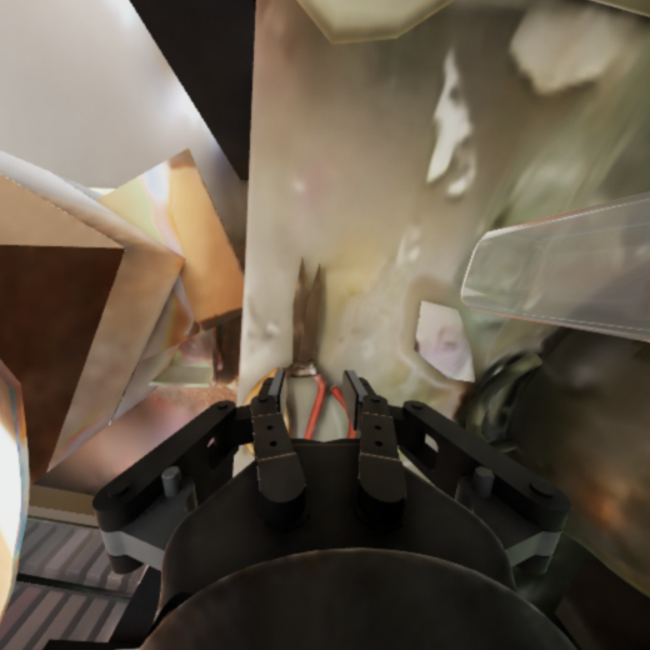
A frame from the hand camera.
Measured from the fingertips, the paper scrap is 5.1in away.
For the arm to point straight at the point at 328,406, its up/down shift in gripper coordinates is 2.2in down.
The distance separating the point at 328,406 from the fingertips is 3.4in.
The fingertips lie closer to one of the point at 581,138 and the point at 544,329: the point at 544,329.
